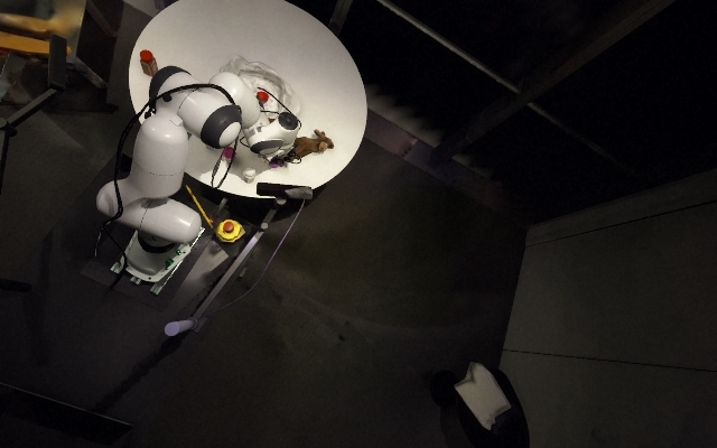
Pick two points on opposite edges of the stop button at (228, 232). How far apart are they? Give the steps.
Real size ≈ 9.6 cm
Edge pixels: (220, 241), (239, 222)
Size in pixels = √((239 − 220)² + (241 − 222)²) = 27 px
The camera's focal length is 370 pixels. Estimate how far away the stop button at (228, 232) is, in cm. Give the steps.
Distance from the camera = focal length × real size ÷ size in pixels = 370 × 9.6 ÷ 27 = 131.6 cm
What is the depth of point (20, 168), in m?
1.86
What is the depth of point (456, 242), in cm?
267.5
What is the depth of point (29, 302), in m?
1.16
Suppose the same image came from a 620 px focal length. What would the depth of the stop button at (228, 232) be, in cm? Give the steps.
Distance from the camera = focal length × real size ÷ size in pixels = 620 × 9.6 ÷ 27 = 220.4 cm
